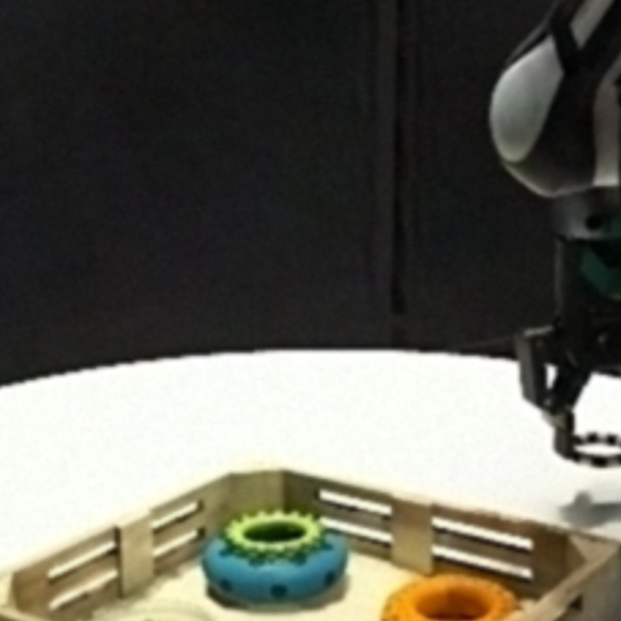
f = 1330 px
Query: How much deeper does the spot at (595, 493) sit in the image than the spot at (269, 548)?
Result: 18.9 cm
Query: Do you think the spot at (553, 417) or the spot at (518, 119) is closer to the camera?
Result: the spot at (518, 119)
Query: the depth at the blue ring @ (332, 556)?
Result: 88.2 cm
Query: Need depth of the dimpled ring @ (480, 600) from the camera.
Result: 83.4 cm
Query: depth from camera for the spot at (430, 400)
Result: 130.8 cm
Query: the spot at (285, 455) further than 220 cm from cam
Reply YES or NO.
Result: NO
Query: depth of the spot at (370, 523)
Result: 93.6 cm
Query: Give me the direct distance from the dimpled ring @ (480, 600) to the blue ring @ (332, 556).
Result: 10.5 cm
